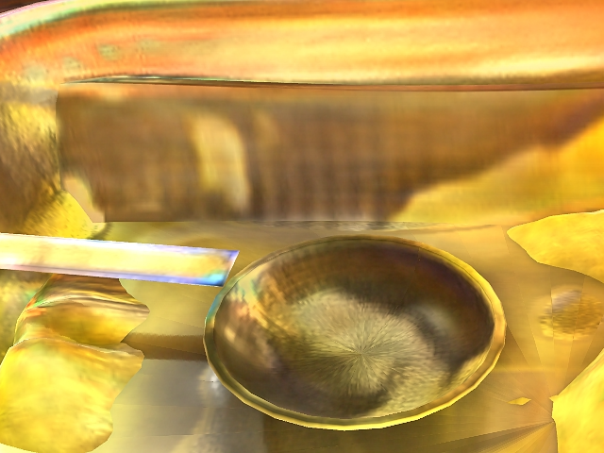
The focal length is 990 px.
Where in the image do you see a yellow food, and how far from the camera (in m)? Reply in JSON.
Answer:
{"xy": [65, 315], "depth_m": 0.222}

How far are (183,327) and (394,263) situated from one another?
0.050 m

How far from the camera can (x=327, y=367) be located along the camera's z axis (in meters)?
0.206

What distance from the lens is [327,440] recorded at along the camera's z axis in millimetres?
191

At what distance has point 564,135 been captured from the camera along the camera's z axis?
23.7 centimetres

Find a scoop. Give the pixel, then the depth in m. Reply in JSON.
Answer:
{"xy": [395, 311], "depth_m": 0.218}

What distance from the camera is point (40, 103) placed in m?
0.258

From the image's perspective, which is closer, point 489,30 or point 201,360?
point 201,360

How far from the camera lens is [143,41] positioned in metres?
0.256

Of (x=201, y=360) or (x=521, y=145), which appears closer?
(x=201, y=360)

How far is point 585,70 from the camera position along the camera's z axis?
0.811ft

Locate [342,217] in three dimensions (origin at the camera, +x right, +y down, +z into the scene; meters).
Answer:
(0.010, -0.002, 0.252)

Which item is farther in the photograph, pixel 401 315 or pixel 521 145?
pixel 521 145

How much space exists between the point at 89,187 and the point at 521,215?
0.372ft

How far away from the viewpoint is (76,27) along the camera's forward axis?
0.255 metres

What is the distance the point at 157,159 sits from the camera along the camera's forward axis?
26.0cm

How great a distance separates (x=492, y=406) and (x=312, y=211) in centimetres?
7.9

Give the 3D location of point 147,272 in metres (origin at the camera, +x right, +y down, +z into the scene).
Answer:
(-0.033, 0.010, 0.213)

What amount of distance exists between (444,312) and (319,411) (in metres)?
0.038
